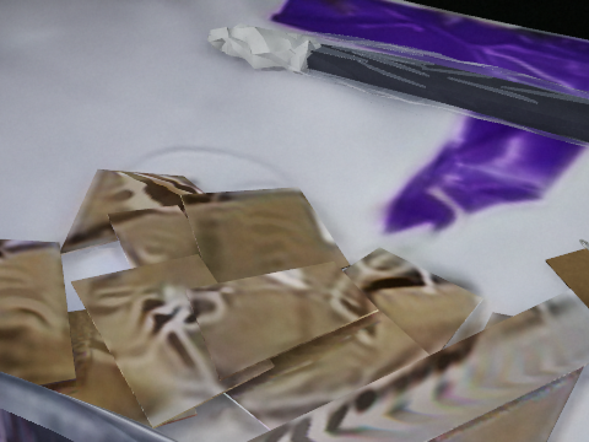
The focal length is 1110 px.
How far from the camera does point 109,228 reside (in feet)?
1.388

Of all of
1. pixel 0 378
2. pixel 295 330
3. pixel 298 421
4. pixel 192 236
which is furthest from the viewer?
pixel 192 236

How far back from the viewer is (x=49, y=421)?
306 millimetres

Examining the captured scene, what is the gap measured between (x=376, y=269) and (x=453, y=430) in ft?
0.258

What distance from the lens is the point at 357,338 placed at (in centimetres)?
37.3

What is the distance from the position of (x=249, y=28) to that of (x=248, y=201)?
0.413ft

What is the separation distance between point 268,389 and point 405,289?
0.224 feet

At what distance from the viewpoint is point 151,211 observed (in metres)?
0.426

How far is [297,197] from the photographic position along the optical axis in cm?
42.9

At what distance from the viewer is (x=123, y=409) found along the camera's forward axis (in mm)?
351

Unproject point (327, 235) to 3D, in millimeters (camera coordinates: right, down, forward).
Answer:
(12, 5, 414)

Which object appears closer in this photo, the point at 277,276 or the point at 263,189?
the point at 277,276

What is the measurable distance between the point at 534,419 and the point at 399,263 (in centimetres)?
8.4

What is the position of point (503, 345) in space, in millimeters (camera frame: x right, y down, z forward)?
(69, 41, 367)

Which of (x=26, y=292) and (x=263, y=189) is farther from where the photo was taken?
(x=263, y=189)

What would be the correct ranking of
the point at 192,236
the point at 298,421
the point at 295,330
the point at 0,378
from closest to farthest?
the point at 0,378, the point at 298,421, the point at 295,330, the point at 192,236

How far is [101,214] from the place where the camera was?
1.411 feet

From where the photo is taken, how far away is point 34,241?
41.4cm

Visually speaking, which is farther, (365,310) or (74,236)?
(74,236)

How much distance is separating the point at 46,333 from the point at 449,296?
0.140 m

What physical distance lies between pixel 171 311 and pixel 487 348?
108mm

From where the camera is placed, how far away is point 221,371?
0.355m

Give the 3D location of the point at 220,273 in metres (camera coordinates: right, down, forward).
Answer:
(-0.027, 0.019, 0.401)
